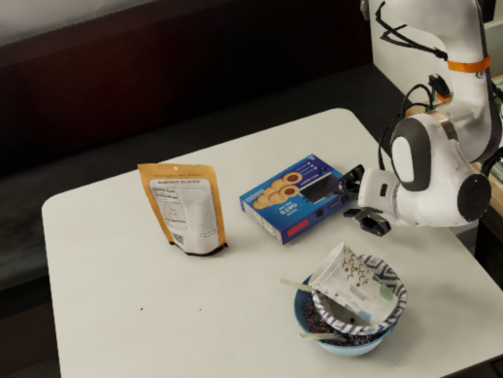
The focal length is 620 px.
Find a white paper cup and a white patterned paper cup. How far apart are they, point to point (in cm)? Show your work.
White paper cup: pixel (329, 260), depth ≈ 103.5 cm
White patterned paper cup: pixel (356, 289), depth ≈ 96.1 cm
Difference across the image ≈ 5.2 cm
Depth difference = 103.5 − 96.1 = 7.4 cm
Distance = √(difference across the image² + depth difference²) = √(5.2² + 7.4²) = 9.0 cm
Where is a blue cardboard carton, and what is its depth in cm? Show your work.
Pixel: (293, 191)
Edge pixels: (257, 223), (338, 172)
Size in the image = √((338 − 257)² + (223 − 172)²) = 96 px
Physical size ≈ 20.2 cm
Distance from the camera = focal length × physical size / size in the image = 620 × 20.2 / 96 = 130.5 cm
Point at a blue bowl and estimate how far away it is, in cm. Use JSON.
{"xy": [337, 349], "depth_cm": 98.2}
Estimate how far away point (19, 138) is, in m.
1.891
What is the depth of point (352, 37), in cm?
205.5
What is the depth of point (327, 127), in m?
1.483
